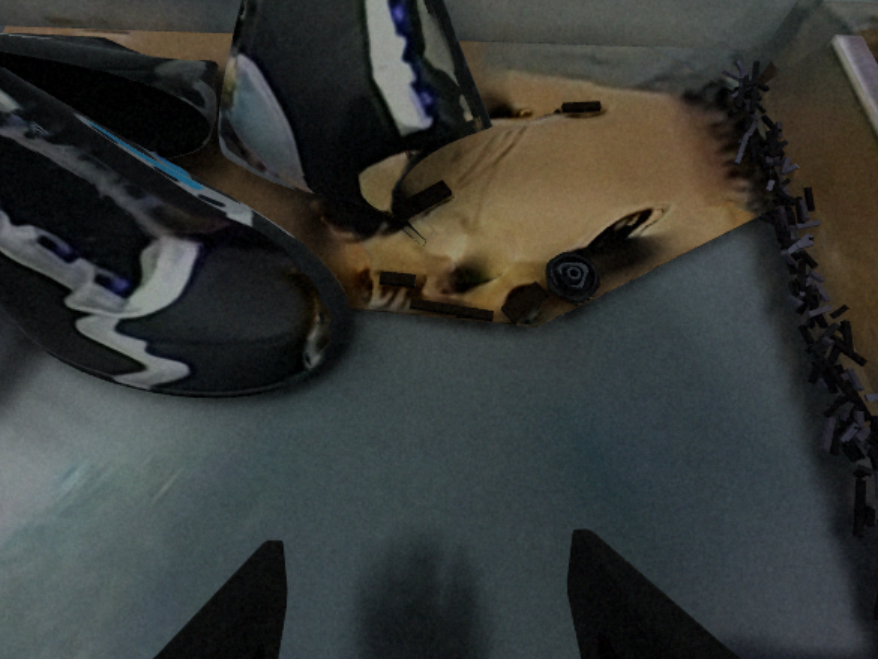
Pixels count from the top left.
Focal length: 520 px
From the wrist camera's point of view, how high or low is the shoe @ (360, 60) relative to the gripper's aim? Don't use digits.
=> ten centimetres up
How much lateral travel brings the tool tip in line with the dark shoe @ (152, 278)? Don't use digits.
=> thirteen centimetres to the left
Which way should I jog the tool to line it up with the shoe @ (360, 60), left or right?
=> left
